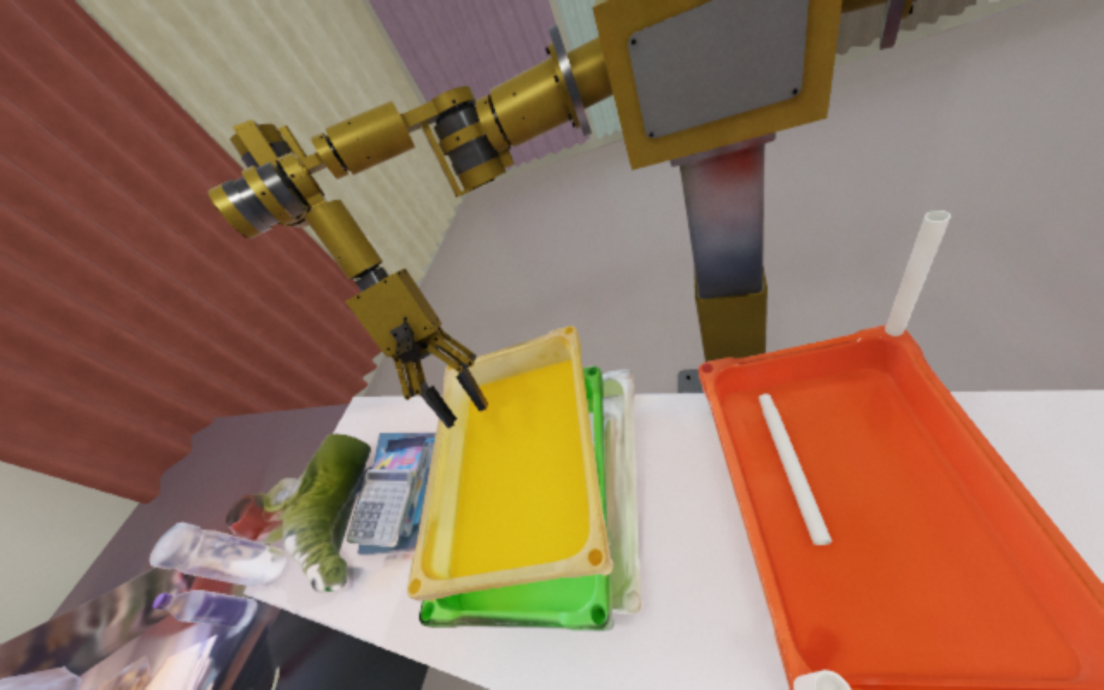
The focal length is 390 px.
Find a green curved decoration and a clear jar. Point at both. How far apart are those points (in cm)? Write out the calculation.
Green curved decoration: pixel (307, 513), depth: about 89.6 cm
Clear jar: pixel (242, 556), depth: about 86.6 cm
Difference in the image plane: about 15.3 cm
Depth difference = 89.6 - 86.6 = 3.0 cm
Total distance = sqrt(difference in the image plane^2 + depth difference^2) = sqrt(15.3^2 + 3.0^2) = 15.6 cm
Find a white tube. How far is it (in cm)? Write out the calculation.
Location: (801, 492)
Edges: (761, 395), (823, 544)
Span in pixels = sqrt((823 - 761)^2 + (544 - 395)^2) = 161 px
Physical span: about 23.2 cm
Depth = focal length * physical span / span in pixels = 390 * 23.2 / 161 = 56.2 cm
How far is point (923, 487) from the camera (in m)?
0.522
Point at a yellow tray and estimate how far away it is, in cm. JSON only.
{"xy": [485, 478], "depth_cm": 72.3}
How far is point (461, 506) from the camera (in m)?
0.705
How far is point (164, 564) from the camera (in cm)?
76.3
